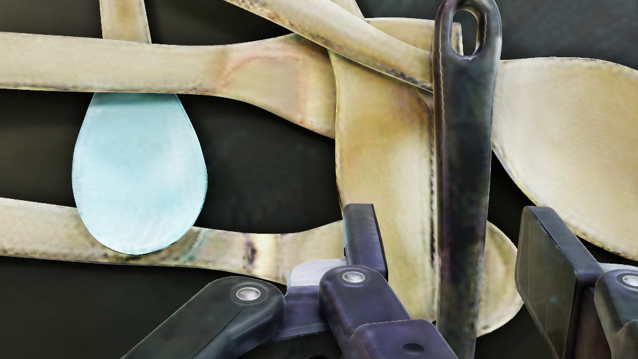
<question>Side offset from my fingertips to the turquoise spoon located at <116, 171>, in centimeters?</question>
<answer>left: 12 cm</answer>
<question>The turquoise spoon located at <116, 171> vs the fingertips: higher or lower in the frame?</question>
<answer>higher</answer>
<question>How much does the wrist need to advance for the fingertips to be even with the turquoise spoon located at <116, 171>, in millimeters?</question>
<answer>142 mm</answer>
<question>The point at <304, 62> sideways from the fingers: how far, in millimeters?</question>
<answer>left: 37 mm</answer>
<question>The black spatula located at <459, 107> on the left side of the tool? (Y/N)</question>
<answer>N</answer>
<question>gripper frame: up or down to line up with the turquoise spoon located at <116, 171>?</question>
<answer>down</answer>
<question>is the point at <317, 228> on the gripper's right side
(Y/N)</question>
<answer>N</answer>
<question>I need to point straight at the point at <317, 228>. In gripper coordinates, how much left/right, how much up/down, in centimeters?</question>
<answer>left: 3 cm; down: 6 cm</answer>
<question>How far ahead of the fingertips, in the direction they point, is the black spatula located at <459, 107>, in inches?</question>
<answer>6 in</answer>
